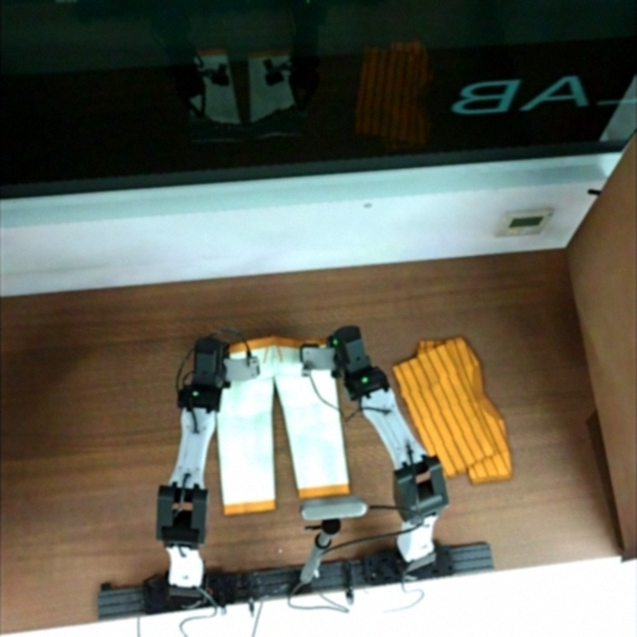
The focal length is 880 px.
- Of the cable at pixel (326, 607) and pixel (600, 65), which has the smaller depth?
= pixel (600, 65)
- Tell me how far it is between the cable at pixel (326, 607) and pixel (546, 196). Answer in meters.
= 1.08
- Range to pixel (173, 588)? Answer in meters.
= 1.81
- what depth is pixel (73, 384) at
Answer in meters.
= 2.13
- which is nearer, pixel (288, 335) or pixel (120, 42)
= pixel (120, 42)
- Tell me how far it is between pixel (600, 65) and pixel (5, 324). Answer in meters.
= 1.49
